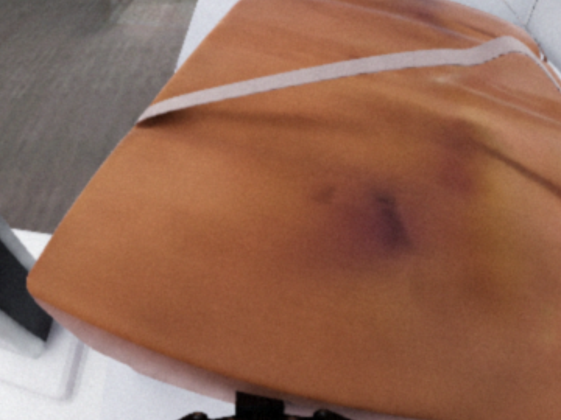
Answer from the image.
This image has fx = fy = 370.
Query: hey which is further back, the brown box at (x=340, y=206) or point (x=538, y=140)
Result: point (x=538, y=140)
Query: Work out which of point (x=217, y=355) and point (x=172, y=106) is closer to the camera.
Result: point (x=217, y=355)
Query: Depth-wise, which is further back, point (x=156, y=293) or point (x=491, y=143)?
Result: point (x=491, y=143)
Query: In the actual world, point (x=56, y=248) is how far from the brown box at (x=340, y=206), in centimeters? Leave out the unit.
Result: 10.5
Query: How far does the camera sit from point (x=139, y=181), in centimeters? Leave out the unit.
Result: 13.3
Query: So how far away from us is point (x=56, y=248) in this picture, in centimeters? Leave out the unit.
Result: 11.3
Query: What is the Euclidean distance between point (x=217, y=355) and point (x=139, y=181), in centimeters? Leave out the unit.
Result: 7.2
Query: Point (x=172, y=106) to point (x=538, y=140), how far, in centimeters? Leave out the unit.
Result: 20.6
